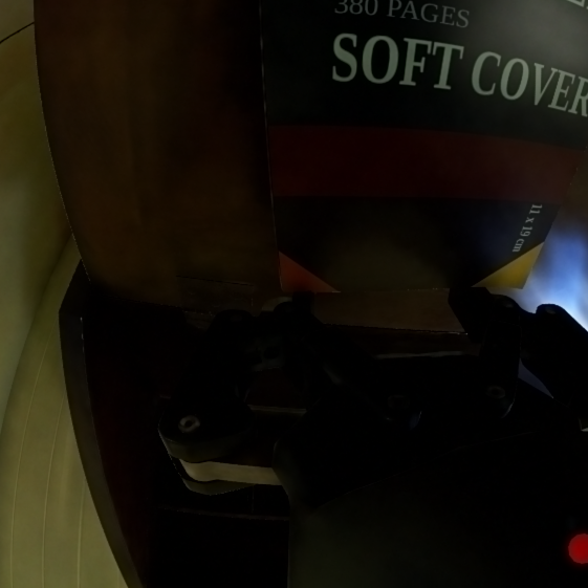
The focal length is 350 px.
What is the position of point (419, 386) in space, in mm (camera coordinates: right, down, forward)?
(34, 26, 88)

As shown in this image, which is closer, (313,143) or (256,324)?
(313,143)

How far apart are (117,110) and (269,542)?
0.653 m

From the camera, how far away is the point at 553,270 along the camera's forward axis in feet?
0.560

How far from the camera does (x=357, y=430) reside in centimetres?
7.8

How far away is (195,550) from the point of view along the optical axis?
0.483 meters

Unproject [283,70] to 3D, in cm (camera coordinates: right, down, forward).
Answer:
(-0.4, -5.6, 7.4)

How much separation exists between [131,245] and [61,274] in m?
0.805

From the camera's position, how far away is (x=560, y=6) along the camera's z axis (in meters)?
0.048

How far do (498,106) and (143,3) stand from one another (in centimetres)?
11.9

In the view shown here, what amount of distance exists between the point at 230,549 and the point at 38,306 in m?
0.697

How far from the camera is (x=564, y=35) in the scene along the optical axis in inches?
2.13

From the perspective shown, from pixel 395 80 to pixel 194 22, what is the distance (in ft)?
0.230

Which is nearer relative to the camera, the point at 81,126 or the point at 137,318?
the point at 81,126

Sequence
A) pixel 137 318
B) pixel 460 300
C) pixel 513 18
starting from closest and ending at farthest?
pixel 513 18 → pixel 460 300 → pixel 137 318

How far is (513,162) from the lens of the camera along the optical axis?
3.52 inches

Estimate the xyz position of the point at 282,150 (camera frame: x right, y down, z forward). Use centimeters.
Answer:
(-0.4, -4.1, 9.2)

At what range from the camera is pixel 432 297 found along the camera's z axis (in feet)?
0.620

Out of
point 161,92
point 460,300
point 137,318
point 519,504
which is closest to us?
point 519,504

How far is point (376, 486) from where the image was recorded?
46 mm

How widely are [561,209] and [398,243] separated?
0.340 ft

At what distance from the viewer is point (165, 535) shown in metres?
0.375

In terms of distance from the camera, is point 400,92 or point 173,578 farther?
point 173,578
